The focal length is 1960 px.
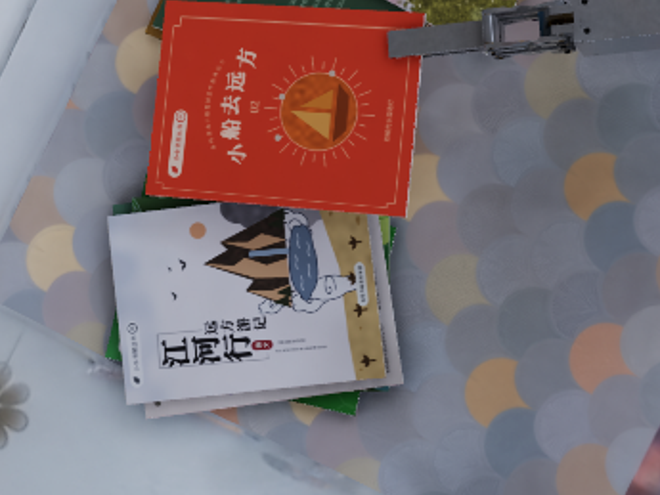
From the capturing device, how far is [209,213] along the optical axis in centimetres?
166.9

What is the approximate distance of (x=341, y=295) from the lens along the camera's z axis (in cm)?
165.6

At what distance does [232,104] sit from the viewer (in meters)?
1.62

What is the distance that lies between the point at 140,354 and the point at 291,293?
140 mm

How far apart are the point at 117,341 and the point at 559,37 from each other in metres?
0.46

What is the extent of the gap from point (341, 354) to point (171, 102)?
25.5cm

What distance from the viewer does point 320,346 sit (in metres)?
1.65

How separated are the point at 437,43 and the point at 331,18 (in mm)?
91

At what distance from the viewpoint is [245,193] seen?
1.61 m

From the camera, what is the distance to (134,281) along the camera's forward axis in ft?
5.48

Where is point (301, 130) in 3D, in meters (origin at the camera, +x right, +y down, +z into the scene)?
(-0.024, -0.096, 1.608)

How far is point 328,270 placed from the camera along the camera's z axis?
165.8 centimetres

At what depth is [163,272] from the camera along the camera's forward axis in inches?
65.73

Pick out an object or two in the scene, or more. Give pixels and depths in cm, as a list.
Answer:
- white book [295, 274]: 166.0 cm
- red book [284, 100]: 161.3 cm

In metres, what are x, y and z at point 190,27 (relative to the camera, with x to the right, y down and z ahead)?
(-0.116, -0.184, 1.633)
